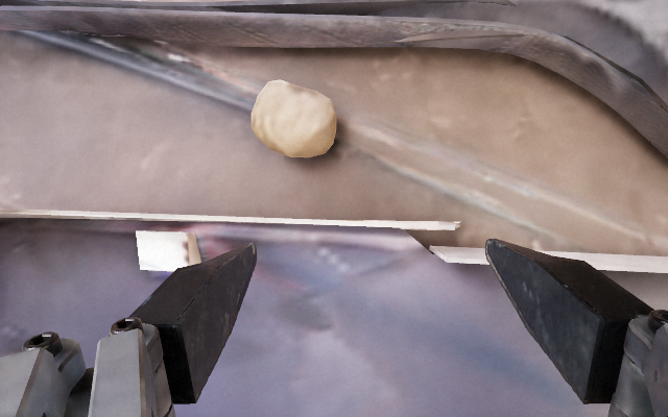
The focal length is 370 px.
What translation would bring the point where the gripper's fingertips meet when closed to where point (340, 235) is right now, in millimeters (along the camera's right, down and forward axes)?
(-9, 3, 78)

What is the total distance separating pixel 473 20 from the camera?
0.222 m

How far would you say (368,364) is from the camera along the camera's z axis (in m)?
0.214

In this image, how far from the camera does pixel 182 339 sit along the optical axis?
0.247 feet

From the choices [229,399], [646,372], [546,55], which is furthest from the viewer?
[546,55]

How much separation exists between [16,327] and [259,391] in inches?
5.60

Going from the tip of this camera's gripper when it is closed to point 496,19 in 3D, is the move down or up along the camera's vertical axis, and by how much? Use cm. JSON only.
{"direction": "up", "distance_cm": 12.6}

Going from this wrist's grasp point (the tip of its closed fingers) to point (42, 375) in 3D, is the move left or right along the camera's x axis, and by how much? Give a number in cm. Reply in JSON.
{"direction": "left", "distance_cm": 5.5}

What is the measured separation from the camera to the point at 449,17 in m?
0.224

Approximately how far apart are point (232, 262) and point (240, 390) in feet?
0.464

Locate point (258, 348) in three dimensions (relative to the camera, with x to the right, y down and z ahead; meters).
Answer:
(-0.046, 0.085, 0.222)

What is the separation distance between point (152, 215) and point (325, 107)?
0.392 ft

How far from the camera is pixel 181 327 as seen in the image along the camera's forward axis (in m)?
0.075

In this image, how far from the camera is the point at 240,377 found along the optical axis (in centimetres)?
21.6

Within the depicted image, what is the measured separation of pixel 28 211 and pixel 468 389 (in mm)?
265

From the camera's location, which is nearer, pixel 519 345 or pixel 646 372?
pixel 646 372

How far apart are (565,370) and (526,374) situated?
16.0 cm

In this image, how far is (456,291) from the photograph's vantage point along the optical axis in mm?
223

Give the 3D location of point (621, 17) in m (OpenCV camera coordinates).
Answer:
(0.166, -0.111, 0.212)

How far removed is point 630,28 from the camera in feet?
0.697

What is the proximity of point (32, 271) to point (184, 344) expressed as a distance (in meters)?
0.203

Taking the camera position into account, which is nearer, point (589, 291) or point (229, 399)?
point (589, 291)

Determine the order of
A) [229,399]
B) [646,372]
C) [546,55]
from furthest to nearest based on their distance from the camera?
1. [546,55]
2. [229,399]
3. [646,372]

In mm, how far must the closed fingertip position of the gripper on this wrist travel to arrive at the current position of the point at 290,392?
124

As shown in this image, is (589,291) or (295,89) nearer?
(589,291)

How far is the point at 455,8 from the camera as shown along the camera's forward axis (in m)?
0.221

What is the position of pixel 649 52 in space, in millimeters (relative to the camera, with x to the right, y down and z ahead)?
(181, -90, 211)
